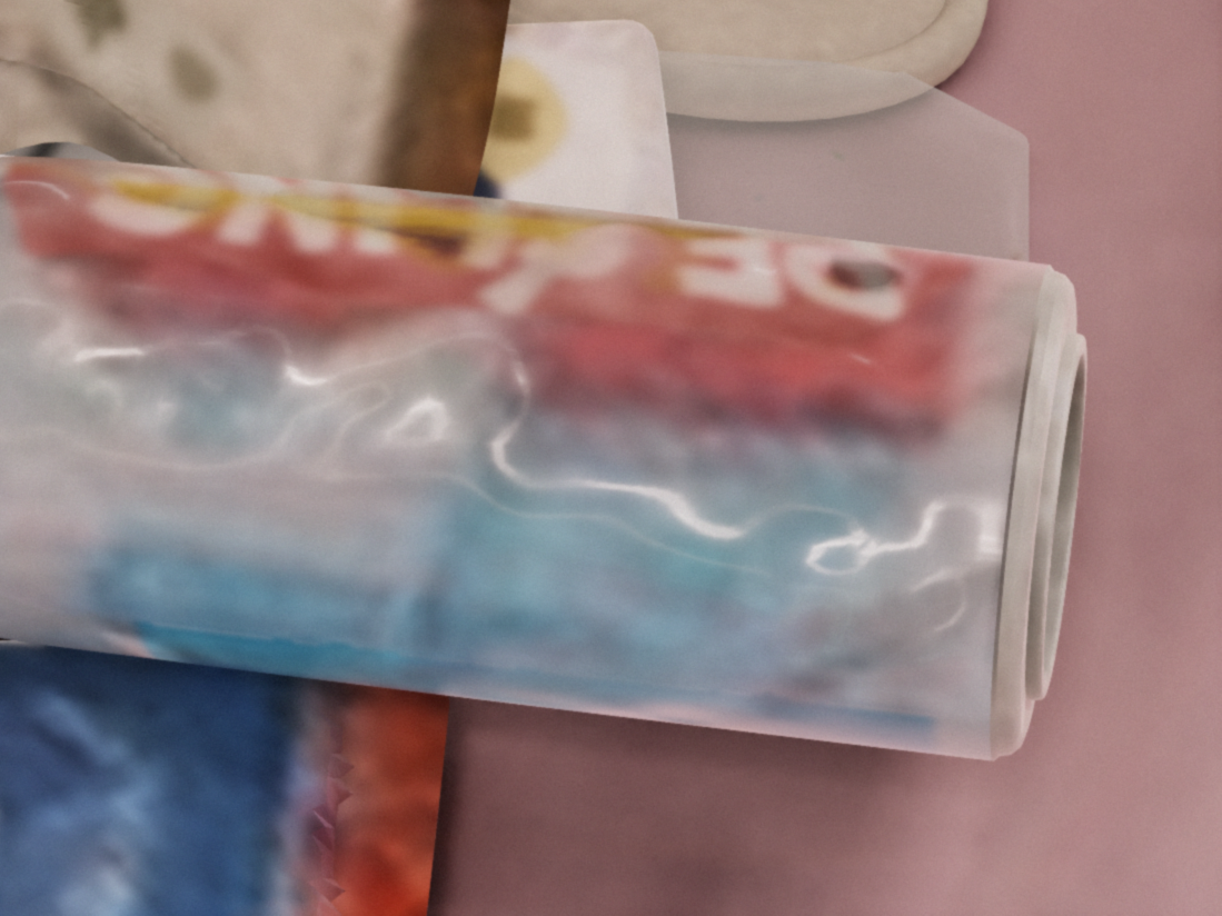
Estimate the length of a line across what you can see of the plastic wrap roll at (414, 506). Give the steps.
Real span ≈ 4.7 cm
Endpoints: (393, 689), (452, 194)
Span in pixels = √((452 - 393)² + (689 - 194)²) = 499 px
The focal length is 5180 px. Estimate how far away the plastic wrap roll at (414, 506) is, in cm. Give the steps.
Distance = focal length · real span / span in pixels = 5180 · 4.7 / 499 = 48.8 cm
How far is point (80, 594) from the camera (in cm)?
48.7
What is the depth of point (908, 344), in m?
0.473
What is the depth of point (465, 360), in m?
0.475
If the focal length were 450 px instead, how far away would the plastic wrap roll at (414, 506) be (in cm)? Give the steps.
Distance = focal length · real span / span in pixels = 450 · 4.7 / 499 = 4.2 cm
